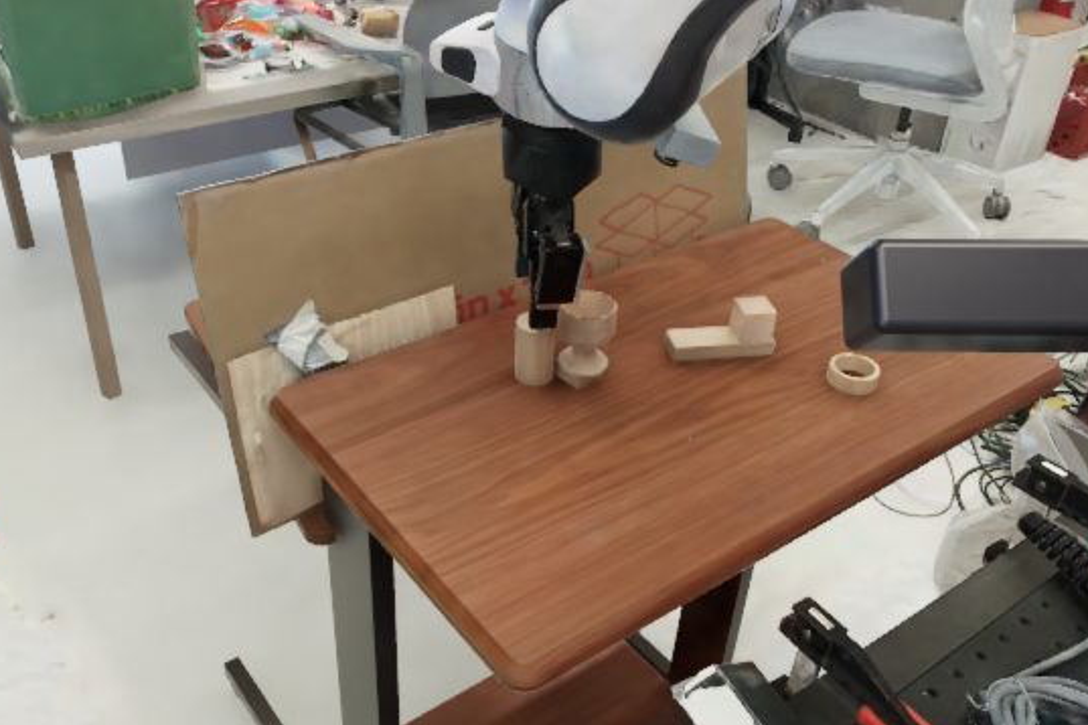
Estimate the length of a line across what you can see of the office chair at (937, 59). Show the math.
Physical size ≈ 53.6 cm
Edges: (798, 34), (1014, 74)
Apparent size = √((1014 - 798)² + (74 - 34)²) = 220 px
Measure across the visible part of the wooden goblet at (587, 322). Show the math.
Physical size ≈ 7.1 cm
Edges: (587, 289), (587, 376)
Apparent size = 376 - 289 = 87 px
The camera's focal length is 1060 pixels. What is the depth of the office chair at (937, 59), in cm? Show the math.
Distance from the camera = focal length · physical size / apparent size = 1060 · 53.6 / 220 = 258.3 cm
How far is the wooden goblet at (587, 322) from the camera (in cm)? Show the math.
Distance from the camera = focal length · physical size / apparent size = 1060 · 7.1 / 87 = 86.5 cm
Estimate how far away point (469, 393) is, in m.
0.860
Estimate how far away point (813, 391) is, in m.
0.876
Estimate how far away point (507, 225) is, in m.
0.964
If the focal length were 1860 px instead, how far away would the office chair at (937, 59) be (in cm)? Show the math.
Distance from the camera = focal length · physical size / apparent size = 1860 · 53.6 / 220 = 453.2 cm
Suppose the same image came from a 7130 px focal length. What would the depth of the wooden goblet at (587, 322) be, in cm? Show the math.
Distance from the camera = focal length · physical size / apparent size = 7130 · 7.1 / 87 = 581.9 cm
